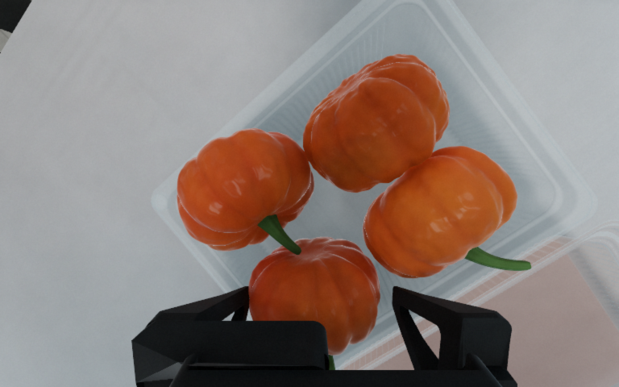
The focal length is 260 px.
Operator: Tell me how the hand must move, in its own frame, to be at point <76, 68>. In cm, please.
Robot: Approximately 21 centimetres to the left, 17 centimetres up and 7 centimetres forward.
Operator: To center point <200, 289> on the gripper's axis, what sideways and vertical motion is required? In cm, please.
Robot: To line the gripper up with point <200, 289> in its own frame, it should move 11 centimetres to the left and 3 centimetres down.
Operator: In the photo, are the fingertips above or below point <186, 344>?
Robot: The fingertips appear above point <186, 344> in the photo.
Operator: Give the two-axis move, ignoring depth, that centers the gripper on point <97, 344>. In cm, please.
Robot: You'd go 22 centimetres to the left and 10 centimetres down.
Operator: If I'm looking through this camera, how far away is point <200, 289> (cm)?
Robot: 24 centimetres.
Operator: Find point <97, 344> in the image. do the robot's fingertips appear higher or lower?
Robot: The robot's fingertips are higher in the image.
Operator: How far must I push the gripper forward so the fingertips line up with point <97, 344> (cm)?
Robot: 7 centimetres along the approach axis.
